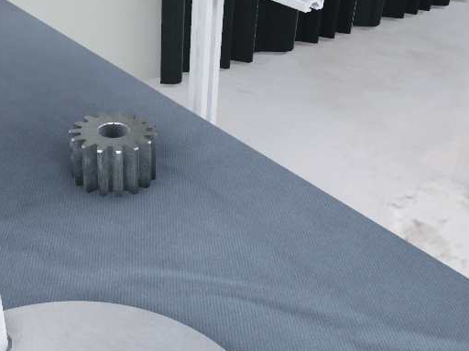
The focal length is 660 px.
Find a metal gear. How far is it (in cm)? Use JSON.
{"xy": [120, 146], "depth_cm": 30.3}
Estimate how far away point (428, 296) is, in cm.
26.2
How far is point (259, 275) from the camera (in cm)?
26.9
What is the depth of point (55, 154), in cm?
34.5
